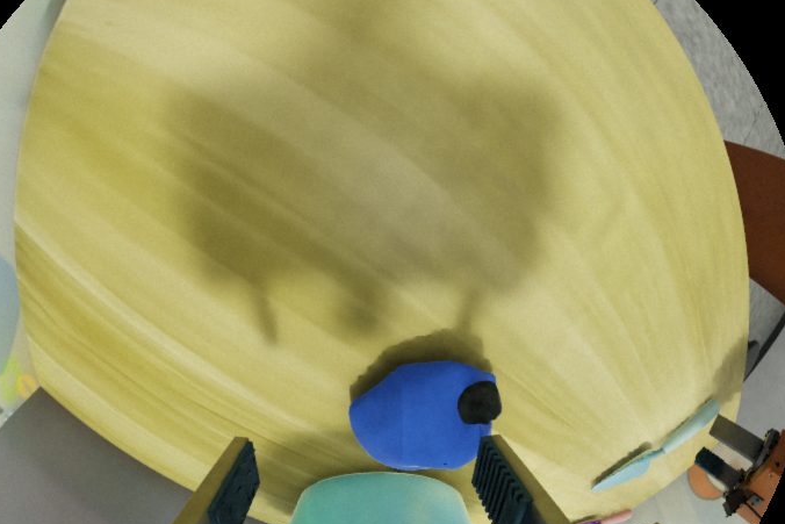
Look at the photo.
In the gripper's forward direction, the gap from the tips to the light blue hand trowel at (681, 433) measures 8.0 centimetres.
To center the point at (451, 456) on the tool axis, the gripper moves 4.0 centimetres to the right and 1.2 centimetres down.
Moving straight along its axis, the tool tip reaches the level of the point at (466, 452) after 2.3 centimetres.
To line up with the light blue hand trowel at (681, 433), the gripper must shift right.
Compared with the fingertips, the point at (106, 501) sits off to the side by 28.1 centimetres to the left.
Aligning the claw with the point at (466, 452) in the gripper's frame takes 4.8 centimetres to the right and 1.2 centimetres down.
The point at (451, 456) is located 4.7 centimetres from the end effector's fingertips.
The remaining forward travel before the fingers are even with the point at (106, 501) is 8.0 centimetres.
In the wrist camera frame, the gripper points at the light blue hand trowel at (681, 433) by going down.
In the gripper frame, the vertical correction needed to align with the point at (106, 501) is 16.4 centimetres down.
